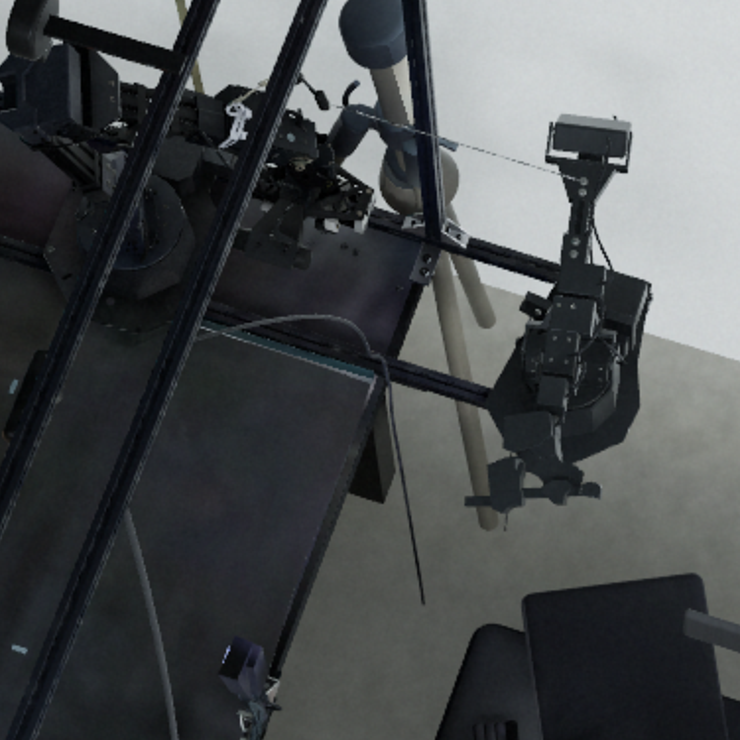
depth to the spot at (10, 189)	14.8 ft.
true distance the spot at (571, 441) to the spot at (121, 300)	1.8 ft.
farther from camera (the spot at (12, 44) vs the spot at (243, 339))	The spot at (243, 339).
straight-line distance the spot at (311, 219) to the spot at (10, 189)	1.2 ft.
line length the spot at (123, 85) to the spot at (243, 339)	1.5 ft.
